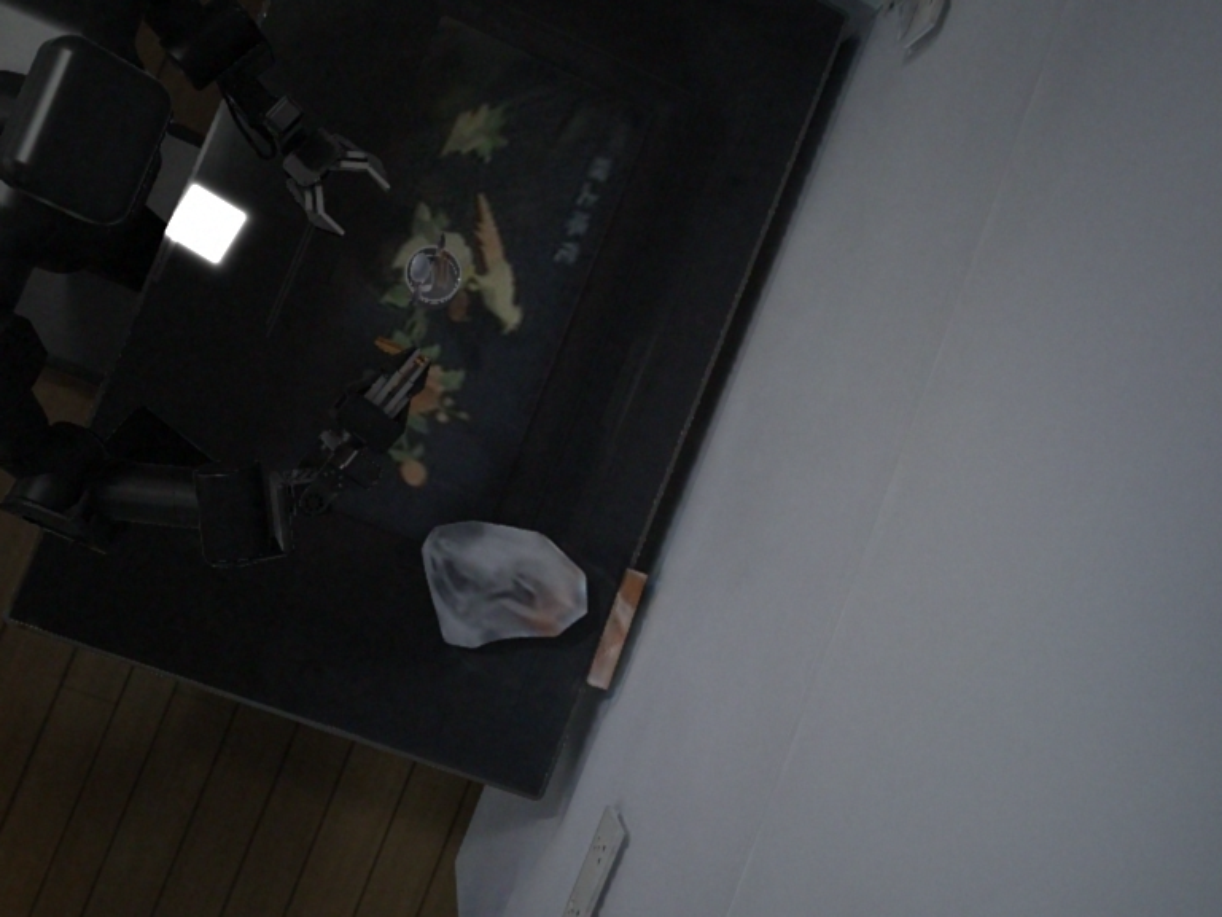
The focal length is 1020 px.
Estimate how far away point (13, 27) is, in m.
0.989
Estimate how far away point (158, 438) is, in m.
1.514
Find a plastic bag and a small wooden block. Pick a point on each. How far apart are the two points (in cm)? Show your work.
Plastic bag: pixel (470, 583), depth ≈ 157.6 cm
Small wooden block: pixel (614, 642), depth ≈ 162.4 cm
Gap across the image ≈ 24.5 cm
Depth gap = 162.4 − 157.6 = 4.8 cm
Straight-line distance = √(gap across the image² + depth gap²) = √(24.5² + 4.8²) = 25.0 cm
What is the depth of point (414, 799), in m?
2.419
